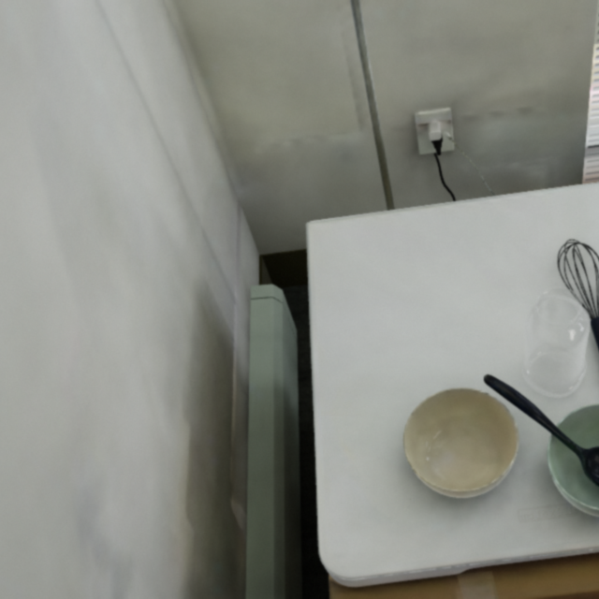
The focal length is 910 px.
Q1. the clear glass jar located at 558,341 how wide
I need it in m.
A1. About 0.08 m across.

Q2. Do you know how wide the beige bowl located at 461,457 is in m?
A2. Probably around 0.15 m.

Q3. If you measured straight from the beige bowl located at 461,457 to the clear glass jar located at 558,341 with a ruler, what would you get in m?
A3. Estimated: 0.21 m.

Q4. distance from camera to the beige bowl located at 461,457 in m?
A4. The beige bowl located at 461,457 sits about 1.24 m away.

